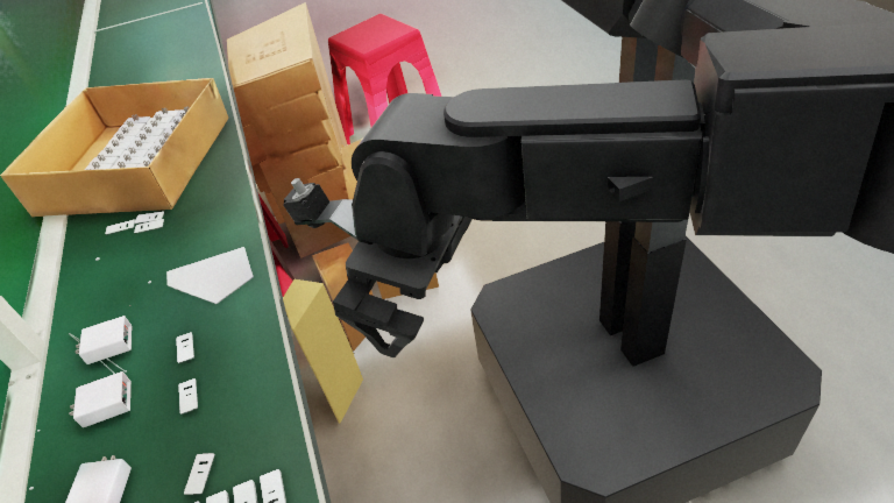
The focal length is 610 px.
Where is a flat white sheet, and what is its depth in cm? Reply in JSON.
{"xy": [221, 276], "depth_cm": 99.5}
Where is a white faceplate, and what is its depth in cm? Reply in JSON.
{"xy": [196, 483], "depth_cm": 73.4}
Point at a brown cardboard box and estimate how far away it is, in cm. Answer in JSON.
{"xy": [63, 183], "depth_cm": 112.9}
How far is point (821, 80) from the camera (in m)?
0.303
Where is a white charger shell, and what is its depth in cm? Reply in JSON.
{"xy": [106, 398], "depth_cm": 81.7}
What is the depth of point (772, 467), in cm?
139.6
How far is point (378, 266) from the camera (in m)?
0.461
